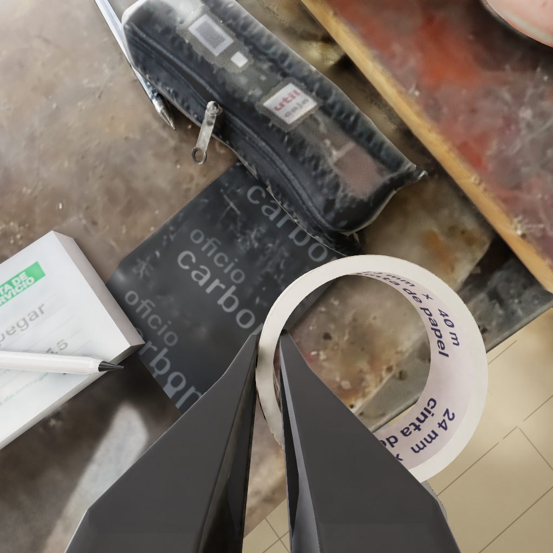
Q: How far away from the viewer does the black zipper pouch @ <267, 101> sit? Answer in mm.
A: 138 mm.
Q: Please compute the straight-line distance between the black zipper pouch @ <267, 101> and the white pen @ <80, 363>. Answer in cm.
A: 18.3 cm.
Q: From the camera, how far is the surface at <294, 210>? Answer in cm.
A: 14.6 cm.
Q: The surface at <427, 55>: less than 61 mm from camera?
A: No.
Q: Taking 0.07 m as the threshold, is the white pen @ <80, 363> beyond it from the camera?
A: Yes.
